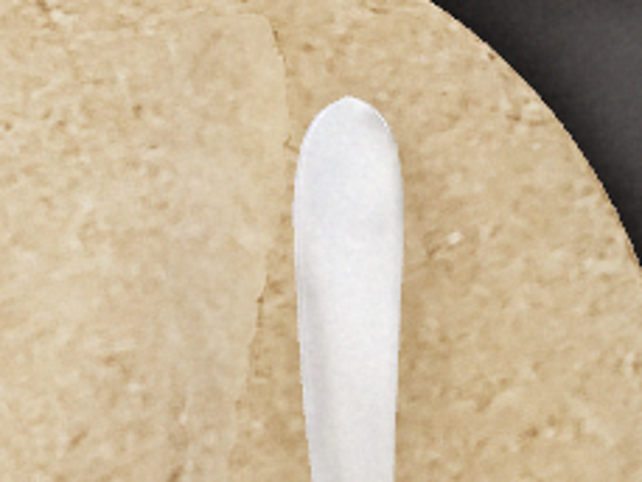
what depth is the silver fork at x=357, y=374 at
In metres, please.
I'd estimate 0.148 meters.
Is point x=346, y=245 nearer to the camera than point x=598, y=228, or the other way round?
Closer: point x=346, y=245
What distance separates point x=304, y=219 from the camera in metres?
Depth: 0.156 meters.
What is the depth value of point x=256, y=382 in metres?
Roughly 0.198 meters.
